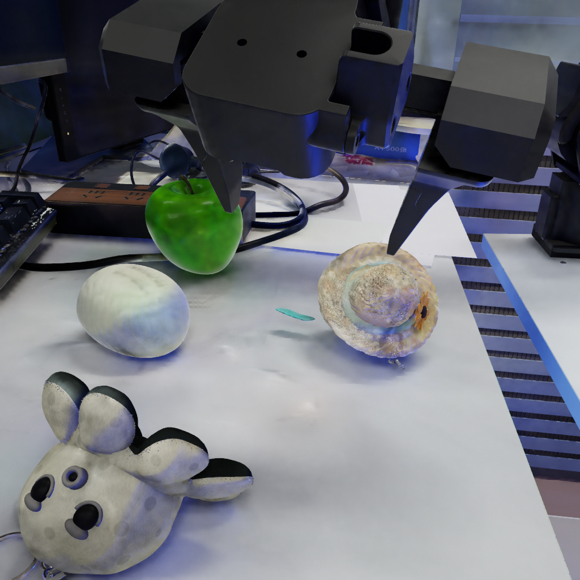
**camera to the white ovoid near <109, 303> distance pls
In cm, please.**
34.0 cm

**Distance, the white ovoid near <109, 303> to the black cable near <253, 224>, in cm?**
24.9 cm

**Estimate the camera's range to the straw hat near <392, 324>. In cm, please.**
34.3 cm

